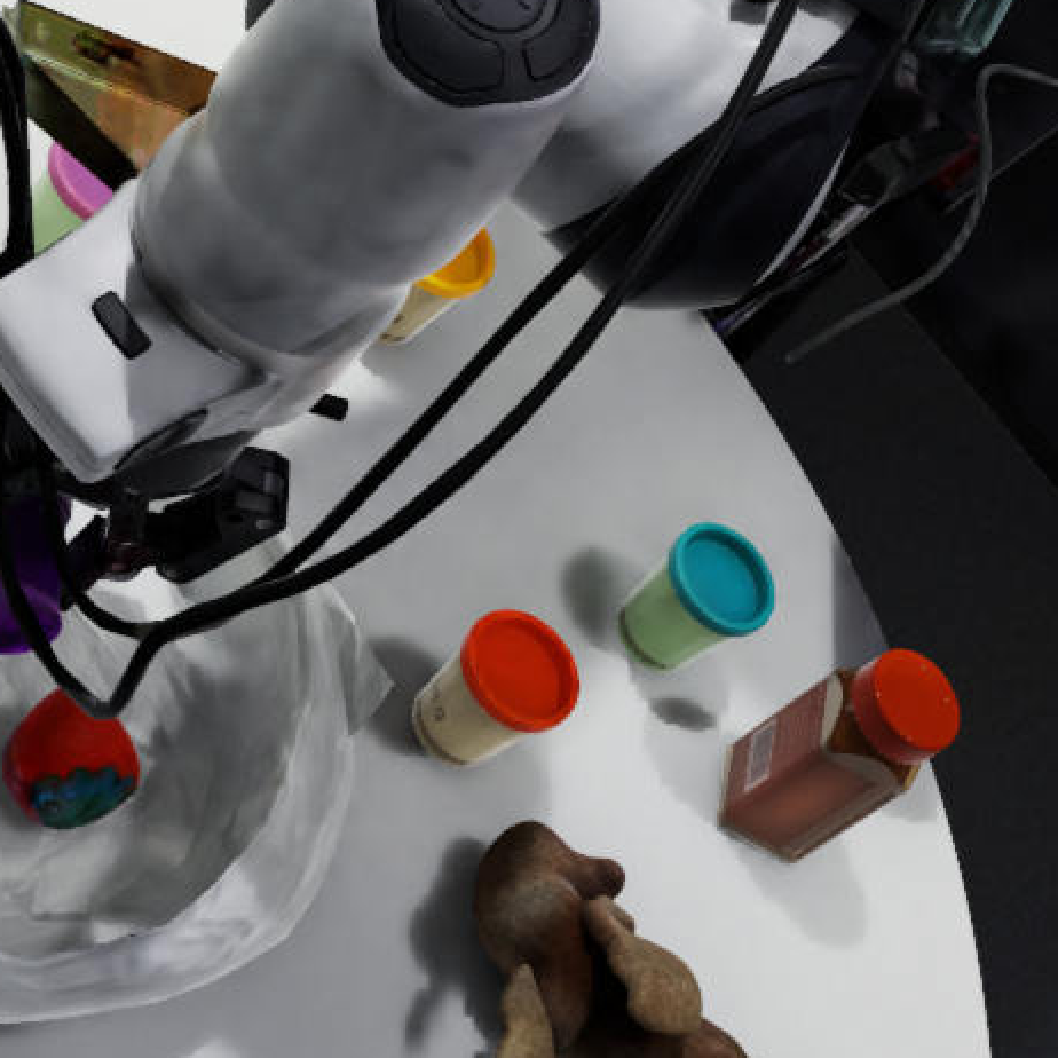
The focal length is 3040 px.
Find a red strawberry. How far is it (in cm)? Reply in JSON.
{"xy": [60, 747], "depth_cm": 107.1}
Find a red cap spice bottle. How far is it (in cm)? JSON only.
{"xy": [793, 754], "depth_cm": 123.3}
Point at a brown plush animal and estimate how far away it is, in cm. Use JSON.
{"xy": [601, 1008], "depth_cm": 112.6}
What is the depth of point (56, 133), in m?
0.97
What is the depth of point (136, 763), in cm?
108.9
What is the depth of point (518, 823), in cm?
117.9
